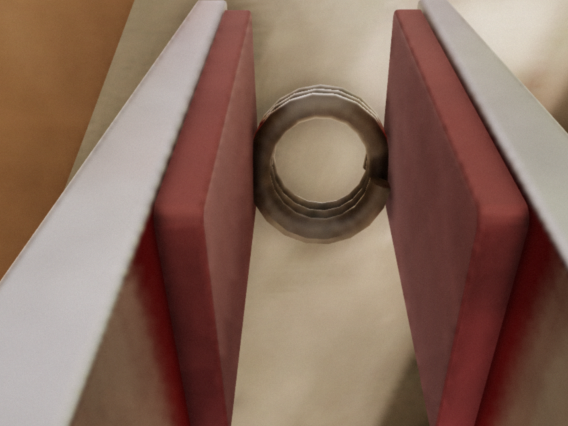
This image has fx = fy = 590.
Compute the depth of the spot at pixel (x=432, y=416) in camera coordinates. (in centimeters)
4.8cm.

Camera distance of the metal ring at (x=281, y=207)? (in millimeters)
About 72mm from the camera.

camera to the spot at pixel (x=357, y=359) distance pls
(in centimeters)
Approximately 11.5cm.

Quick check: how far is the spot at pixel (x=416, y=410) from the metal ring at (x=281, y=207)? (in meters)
0.066m or so.

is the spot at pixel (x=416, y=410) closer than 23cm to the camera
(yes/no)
yes

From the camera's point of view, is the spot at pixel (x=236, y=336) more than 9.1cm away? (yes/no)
no

